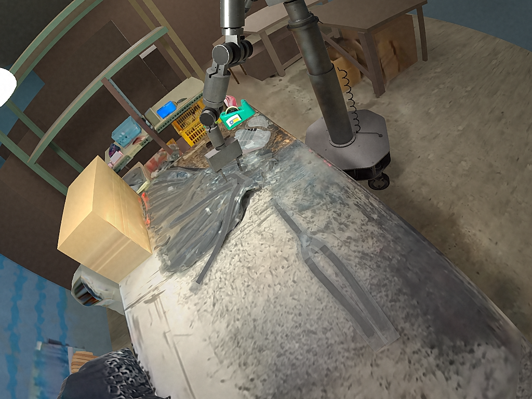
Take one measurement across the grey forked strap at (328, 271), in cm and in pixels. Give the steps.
Real size ≈ 12.3 cm
Edges: (316, 283), (344, 259)
Size in pixels = √((344 - 316)² + (283 - 259)²) = 37 px
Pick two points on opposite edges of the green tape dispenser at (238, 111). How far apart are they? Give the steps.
Real size ≈ 18.9 cm
Edges: (223, 122), (249, 105)
Size in pixels = √((249 - 223)² + (122 - 105)²) = 31 px
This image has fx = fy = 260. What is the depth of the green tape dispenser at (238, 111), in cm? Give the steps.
Distance = focal length × real size / size in pixels = 260 × 18.9 / 31 = 158.5 cm
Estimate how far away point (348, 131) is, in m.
1.548
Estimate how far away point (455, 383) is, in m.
0.443
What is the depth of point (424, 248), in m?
0.715
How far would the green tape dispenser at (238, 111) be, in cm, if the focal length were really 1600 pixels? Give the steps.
Distance = focal length × real size / size in pixels = 1600 × 18.9 / 31 = 975.5 cm
